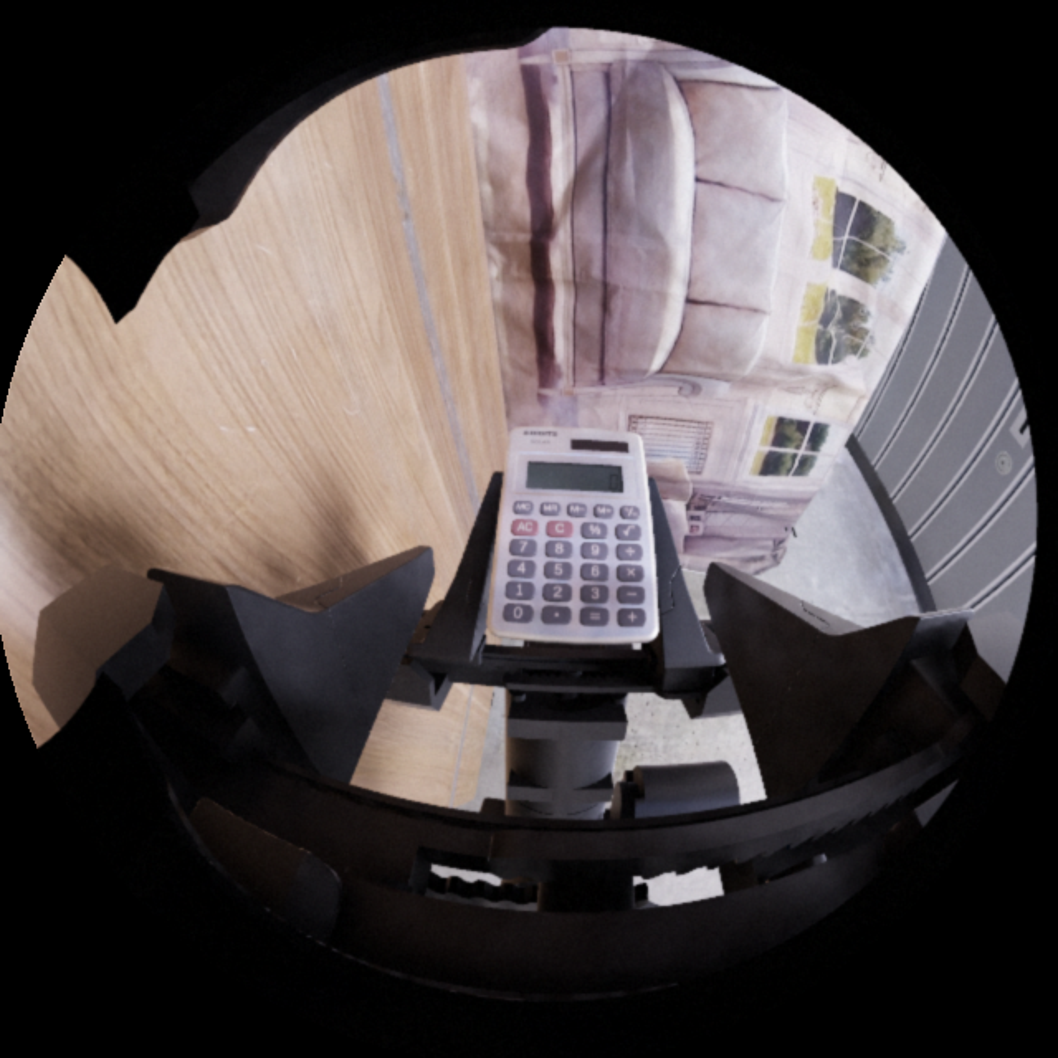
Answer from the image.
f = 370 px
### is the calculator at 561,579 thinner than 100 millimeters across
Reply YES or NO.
YES

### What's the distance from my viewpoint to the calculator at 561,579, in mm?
122 millimeters

